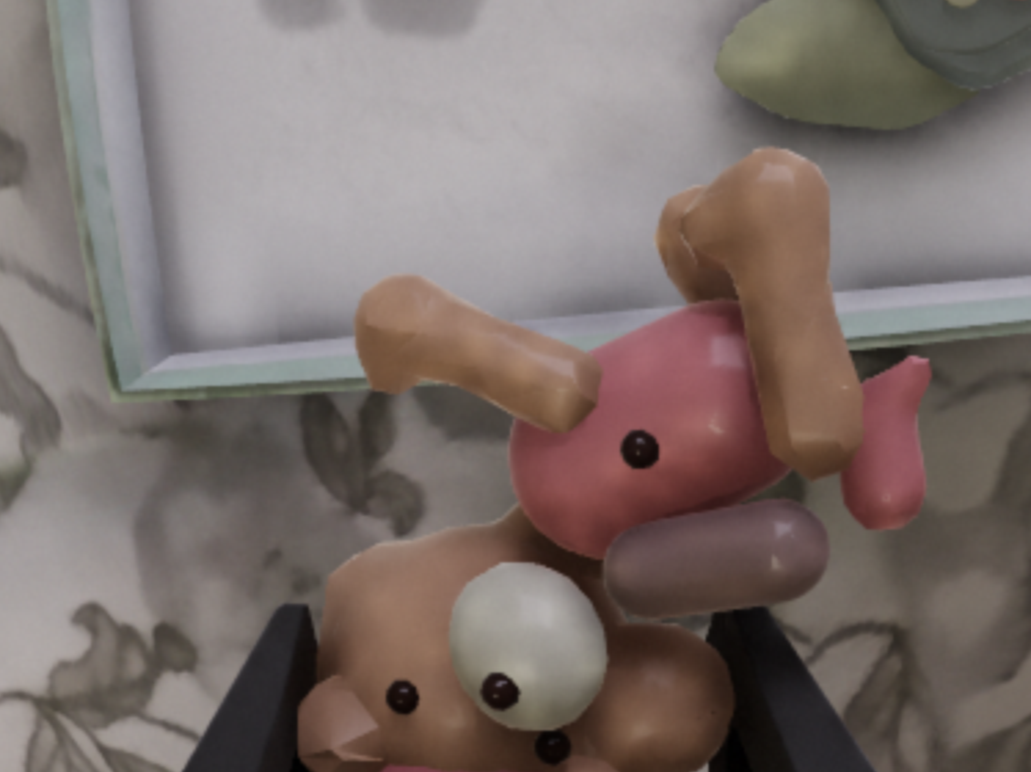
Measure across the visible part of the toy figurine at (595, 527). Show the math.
Actual size: about 5.1 cm
Endpoints: (466, 300), (720, 746)
Apparent size = sqrt((720 - 466)^2 + (746 - 300)^2) = 513 px
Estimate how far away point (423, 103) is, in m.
0.196
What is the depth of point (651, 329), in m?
0.099
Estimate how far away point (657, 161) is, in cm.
19.7
